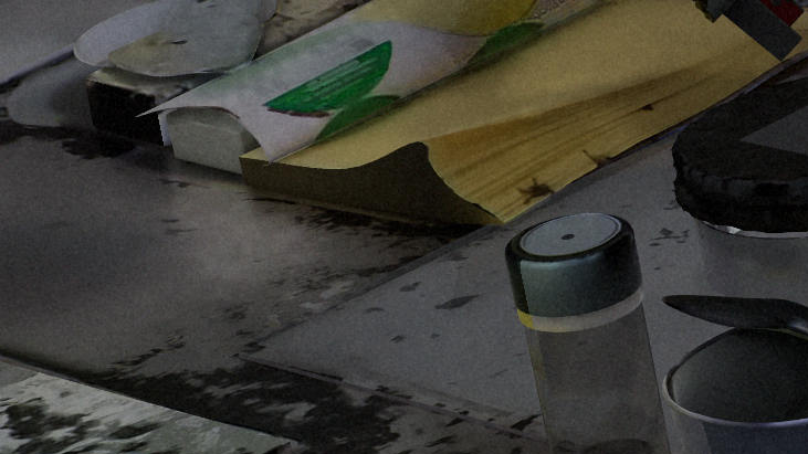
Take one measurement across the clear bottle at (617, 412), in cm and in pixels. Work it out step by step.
Physical span: about 7.0 cm
Edges: (545, 427), (660, 404)
Span in pixels = sqrt((660 - 545)^2 + (427 - 404)^2) = 117 px
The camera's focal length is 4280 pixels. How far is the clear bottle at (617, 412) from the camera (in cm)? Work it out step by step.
Depth = focal length * physical span / span in pixels = 4280 * 7.0 / 117 = 256.1 cm
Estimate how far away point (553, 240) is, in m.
2.506
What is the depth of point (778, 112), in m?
2.898
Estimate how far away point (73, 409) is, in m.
2.858
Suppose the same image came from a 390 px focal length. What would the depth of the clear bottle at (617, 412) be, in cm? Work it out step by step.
Depth = focal length * physical span / span in pixels = 390 * 7.0 / 117 = 23.3 cm
